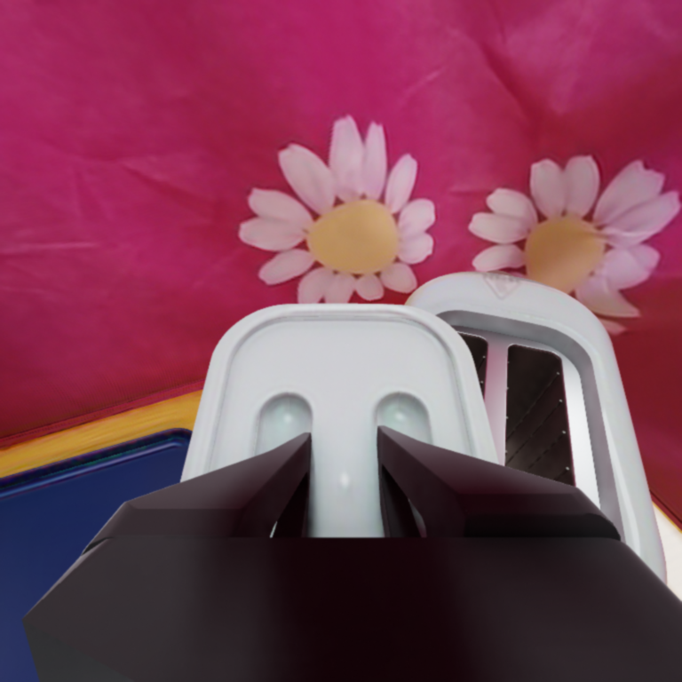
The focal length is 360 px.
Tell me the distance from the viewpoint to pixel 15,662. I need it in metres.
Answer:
0.237 metres
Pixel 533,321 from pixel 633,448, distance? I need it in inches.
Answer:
3.3 inches
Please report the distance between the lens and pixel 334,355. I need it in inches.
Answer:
5.7 inches
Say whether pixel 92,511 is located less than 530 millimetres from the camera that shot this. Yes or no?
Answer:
yes
